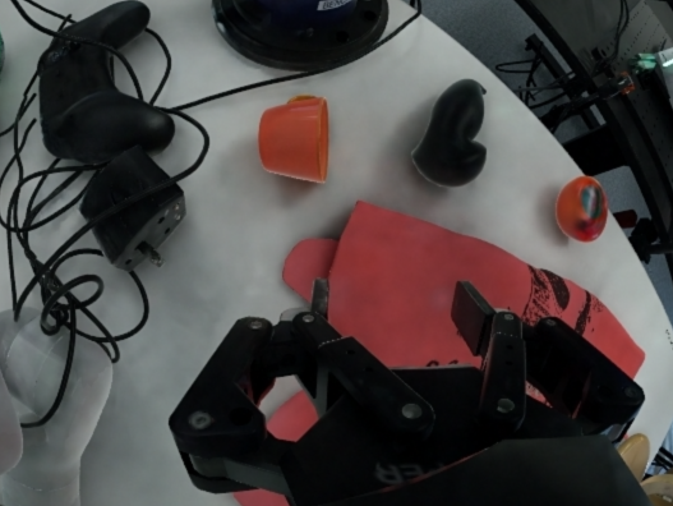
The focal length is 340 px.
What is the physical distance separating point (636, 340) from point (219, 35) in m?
0.575

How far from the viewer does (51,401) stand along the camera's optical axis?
142 millimetres

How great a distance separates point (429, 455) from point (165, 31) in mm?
345

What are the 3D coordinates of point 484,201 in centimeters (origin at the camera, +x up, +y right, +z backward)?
(4.4, 12.7, -27.0)

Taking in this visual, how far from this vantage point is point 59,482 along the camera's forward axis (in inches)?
5.90

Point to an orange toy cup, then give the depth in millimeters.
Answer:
(307, 119), 191 millimeters

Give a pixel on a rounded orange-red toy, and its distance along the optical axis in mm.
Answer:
[590,217], 240 mm

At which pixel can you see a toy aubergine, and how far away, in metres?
(443, 134), 0.222 metres

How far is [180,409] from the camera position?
7.2 cm

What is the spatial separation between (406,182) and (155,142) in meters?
0.192

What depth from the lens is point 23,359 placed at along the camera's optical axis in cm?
14.2

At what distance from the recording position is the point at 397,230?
0.223 metres

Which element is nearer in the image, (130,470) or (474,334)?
(474,334)

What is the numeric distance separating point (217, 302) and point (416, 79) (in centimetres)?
24.7

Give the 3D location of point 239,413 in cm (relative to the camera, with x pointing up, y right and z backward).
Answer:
(-3.9, -2.3, -7.3)

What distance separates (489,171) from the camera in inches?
10.76

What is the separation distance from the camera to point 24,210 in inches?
7.99

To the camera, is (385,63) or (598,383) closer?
(598,383)

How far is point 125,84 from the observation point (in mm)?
225

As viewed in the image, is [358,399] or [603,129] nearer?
[358,399]
